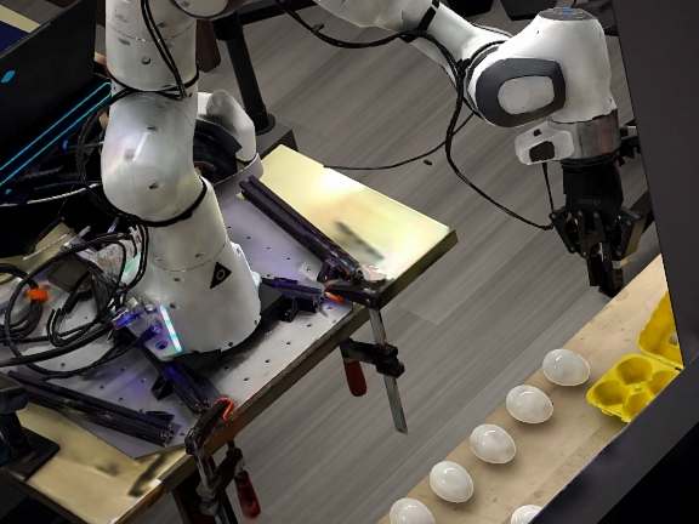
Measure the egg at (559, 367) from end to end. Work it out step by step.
True size ~ 5.9 cm
Endpoints: (542, 367), (588, 367)
Size in the image = 588 - 542 = 46 px
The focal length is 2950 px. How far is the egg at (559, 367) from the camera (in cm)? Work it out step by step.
Distance from the camera = focal length * true size / size in the image = 2950 * 5.9 / 46 = 378.4 cm
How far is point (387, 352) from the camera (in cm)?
400.2
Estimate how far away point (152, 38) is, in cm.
346.8
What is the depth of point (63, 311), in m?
4.060
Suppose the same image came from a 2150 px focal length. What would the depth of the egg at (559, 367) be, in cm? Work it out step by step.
Distance from the camera = focal length * true size / size in the image = 2150 * 5.9 / 46 = 275.8 cm
